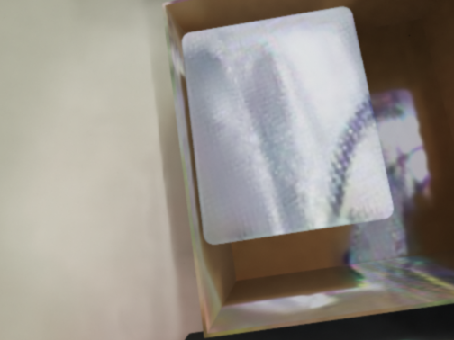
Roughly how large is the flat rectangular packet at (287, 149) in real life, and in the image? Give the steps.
Physical size ≈ 24.2 cm
Opposite edges: (267, 18), (300, 231)
Size in pixels = √((300 - 267)² + (231 - 18)²) = 216 px
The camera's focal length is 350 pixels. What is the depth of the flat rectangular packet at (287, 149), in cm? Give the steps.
Depth = focal length · physical size / size in pixels = 350 · 24.2 / 216 = 39.2 cm
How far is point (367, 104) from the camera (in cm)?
38.4
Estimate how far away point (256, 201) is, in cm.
37.7
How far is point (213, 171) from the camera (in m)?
0.39
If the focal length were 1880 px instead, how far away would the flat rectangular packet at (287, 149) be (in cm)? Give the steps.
Depth = focal length · physical size / size in pixels = 1880 · 24.2 / 216 = 210.6 cm
